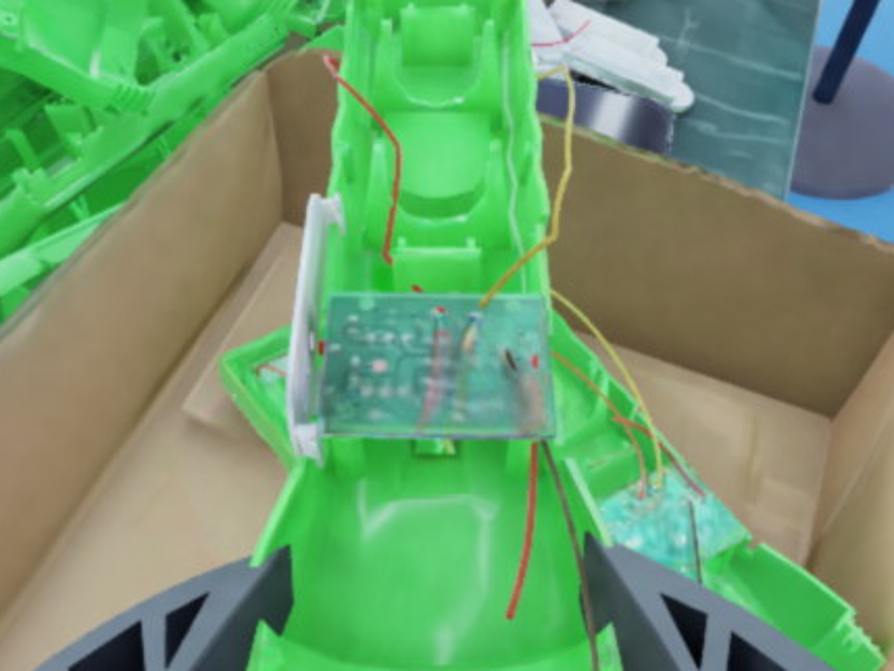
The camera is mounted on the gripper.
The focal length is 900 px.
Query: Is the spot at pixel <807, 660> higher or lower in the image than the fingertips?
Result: lower
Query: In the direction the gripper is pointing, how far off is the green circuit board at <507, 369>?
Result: roughly 17 mm
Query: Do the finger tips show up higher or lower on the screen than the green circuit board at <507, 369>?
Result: lower
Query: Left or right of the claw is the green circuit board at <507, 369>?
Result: right
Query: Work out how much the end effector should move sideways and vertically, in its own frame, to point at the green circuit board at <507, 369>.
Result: right 11 mm, up 26 mm
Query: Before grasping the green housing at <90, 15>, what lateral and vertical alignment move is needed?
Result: left 108 mm, up 73 mm
